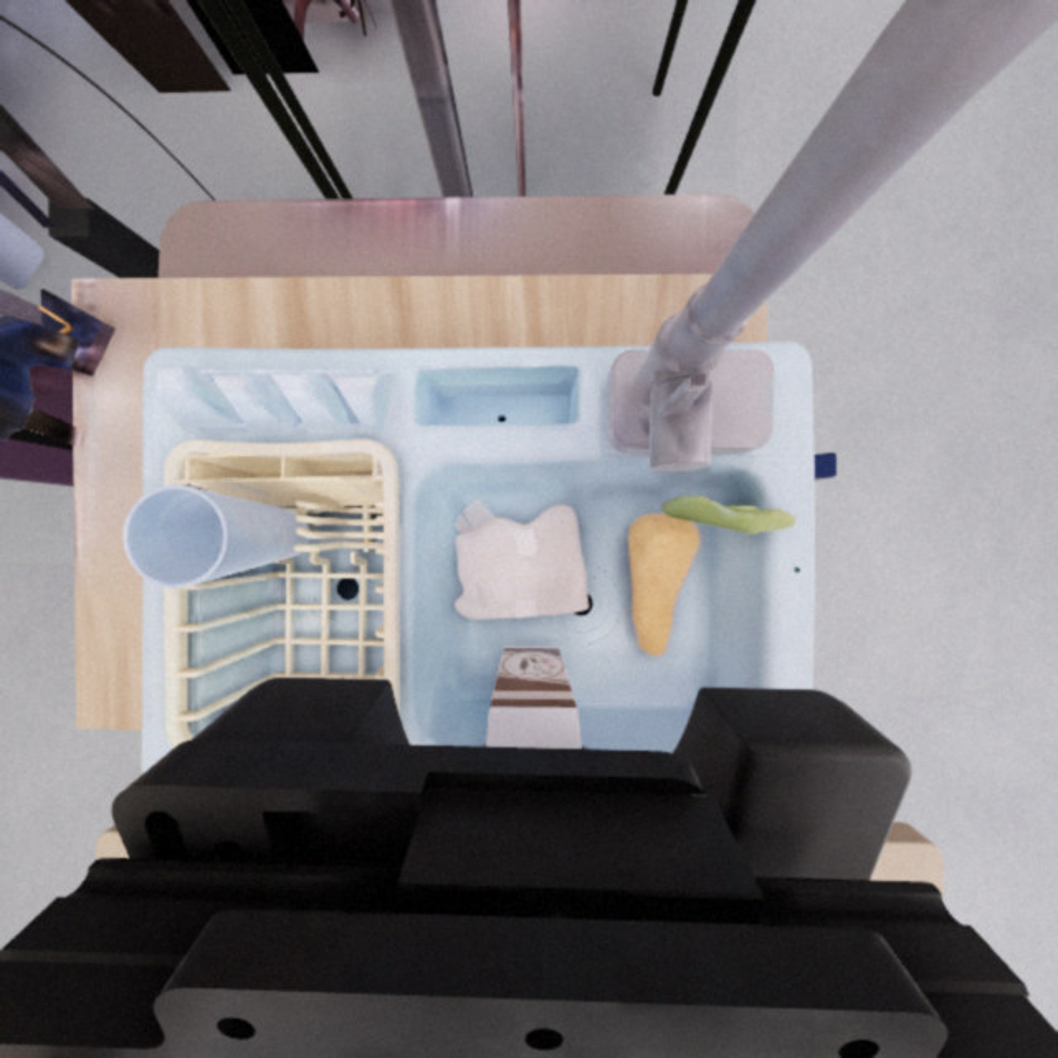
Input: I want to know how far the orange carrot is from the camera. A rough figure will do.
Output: 0.20 m.
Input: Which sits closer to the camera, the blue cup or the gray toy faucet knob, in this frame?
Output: The gray toy faucet knob.
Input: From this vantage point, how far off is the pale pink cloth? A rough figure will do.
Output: 0.23 m.
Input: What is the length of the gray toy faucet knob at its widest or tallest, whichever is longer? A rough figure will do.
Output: 0.04 m.
